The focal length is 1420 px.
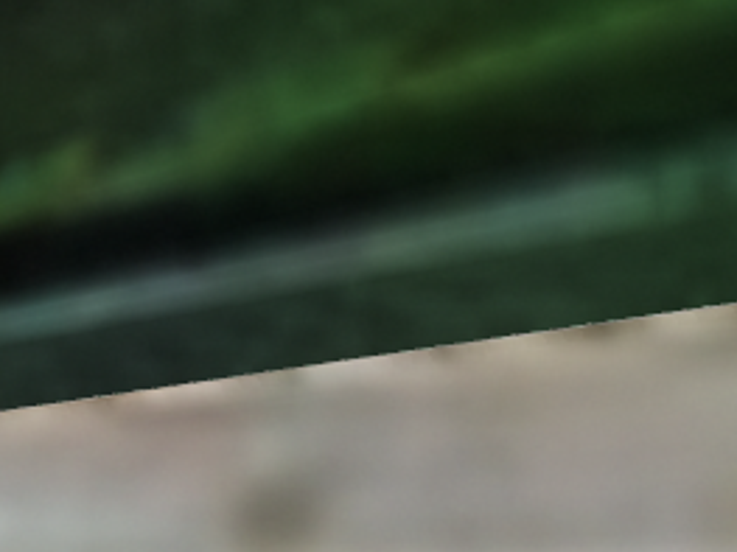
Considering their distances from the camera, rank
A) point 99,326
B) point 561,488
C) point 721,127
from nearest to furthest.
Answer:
1. point 561,488
2. point 721,127
3. point 99,326

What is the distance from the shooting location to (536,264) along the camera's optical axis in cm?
23.8

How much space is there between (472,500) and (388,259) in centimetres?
16.5

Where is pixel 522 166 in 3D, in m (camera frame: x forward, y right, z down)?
(0.243, 0.026, -0.018)

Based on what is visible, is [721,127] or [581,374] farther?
[721,127]

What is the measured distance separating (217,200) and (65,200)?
0.052 m

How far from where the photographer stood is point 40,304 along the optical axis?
1.073 feet

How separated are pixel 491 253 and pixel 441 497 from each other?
149 millimetres

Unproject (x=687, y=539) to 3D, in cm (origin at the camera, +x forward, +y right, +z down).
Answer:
(8.5, 1.9, 1.5)

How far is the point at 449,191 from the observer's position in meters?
0.252

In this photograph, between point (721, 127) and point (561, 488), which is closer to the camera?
point (561, 488)

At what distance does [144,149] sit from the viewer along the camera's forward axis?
1.017 feet

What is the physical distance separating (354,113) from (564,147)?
1.91 inches

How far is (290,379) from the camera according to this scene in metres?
0.108

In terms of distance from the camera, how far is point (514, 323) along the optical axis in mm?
239

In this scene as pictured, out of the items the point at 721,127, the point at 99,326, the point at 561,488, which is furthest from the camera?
the point at 99,326

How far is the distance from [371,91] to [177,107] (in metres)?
0.055

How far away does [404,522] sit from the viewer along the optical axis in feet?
0.324

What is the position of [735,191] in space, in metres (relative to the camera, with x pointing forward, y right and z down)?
(0.217, 0.054, -0.013)

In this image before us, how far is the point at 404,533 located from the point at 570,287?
139 millimetres

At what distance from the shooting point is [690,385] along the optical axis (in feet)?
0.283

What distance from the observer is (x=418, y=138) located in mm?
259
